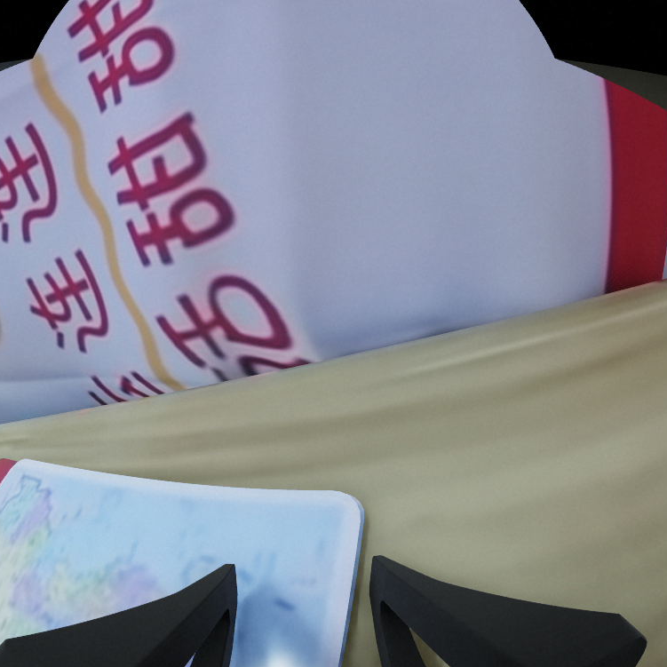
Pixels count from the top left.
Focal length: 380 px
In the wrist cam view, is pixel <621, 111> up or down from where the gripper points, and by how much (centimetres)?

19.4 cm up

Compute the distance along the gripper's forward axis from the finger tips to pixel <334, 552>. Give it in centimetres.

1.0 cm

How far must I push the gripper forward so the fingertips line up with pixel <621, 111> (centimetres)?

3.8 cm

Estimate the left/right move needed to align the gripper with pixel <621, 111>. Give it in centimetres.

17.7 cm to the right

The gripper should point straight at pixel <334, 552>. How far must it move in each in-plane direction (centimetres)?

1.0 cm to the right; 0.4 cm up

